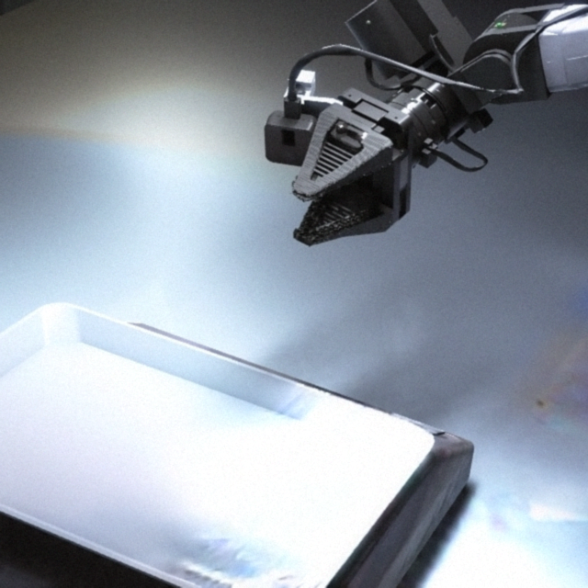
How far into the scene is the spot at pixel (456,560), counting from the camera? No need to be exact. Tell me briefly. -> Roughly 1.1 m.
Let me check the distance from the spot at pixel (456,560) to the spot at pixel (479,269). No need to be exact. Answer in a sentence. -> They're about 0.5 m apart.
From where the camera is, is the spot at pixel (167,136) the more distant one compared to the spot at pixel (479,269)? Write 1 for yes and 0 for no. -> 1
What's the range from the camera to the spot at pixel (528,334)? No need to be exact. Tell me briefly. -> 1.4 m, roughly.
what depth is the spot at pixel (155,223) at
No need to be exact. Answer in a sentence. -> I'd say 1.5 m.
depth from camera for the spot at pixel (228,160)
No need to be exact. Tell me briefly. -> 1.7 m.
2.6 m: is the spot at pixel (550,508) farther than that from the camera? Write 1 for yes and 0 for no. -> 0
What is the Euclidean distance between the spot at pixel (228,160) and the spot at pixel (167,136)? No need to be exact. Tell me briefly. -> roughly 0.1 m
